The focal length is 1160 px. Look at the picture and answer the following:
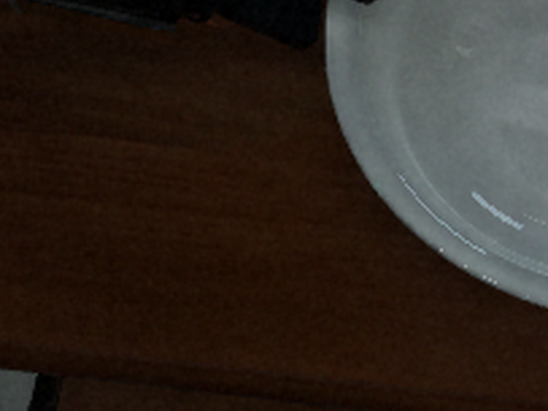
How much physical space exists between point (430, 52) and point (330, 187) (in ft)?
0.22

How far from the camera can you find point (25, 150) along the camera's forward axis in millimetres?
483

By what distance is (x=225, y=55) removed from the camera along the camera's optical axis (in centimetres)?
49.1

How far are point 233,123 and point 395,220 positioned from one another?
0.08 m

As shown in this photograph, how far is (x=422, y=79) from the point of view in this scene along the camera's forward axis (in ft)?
1.50

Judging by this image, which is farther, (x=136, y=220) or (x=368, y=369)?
(x=136, y=220)

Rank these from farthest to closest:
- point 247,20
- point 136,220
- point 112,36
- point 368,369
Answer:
point 112,36, point 136,220, point 368,369, point 247,20

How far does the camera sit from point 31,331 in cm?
45.5

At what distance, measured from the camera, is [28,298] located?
1.507 ft

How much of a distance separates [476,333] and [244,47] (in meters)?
0.16

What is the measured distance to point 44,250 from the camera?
18.35 inches

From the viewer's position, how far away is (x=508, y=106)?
1.528 ft

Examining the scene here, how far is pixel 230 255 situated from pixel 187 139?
0.05 m

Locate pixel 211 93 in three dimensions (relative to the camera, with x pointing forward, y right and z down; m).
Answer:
(0.485, -0.026, -0.047)

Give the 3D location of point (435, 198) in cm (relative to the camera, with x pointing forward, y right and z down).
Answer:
(40.0, 5.6, -0.2)

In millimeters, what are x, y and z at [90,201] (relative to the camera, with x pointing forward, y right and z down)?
(472, -73, -2)

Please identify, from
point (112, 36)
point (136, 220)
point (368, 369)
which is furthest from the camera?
point (112, 36)

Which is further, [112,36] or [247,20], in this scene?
[112,36]

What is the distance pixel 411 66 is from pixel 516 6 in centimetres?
5.9

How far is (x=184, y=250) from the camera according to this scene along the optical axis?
1.513ft

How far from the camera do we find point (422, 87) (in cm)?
45.8
